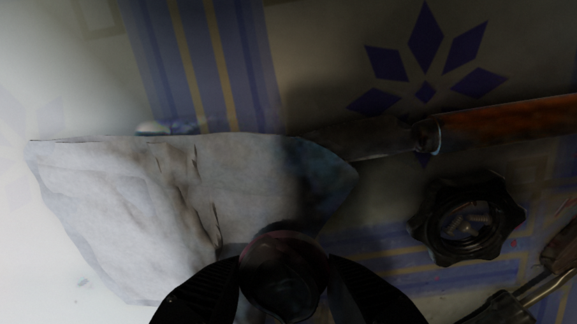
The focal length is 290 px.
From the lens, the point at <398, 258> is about twenty-one centimetres away.
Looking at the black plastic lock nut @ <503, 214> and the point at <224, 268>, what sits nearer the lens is the point at <224, 268>.
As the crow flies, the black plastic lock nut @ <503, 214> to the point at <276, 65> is seventeen centimetres.
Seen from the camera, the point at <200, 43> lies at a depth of fifteen centimetres.
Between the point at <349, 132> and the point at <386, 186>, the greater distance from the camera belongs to the point at <386, 186>.
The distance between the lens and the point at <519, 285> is twenty-three centimetres.
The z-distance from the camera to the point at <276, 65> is sixteen centimetres.
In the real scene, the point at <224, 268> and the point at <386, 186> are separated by eleven centimetres, point to point.
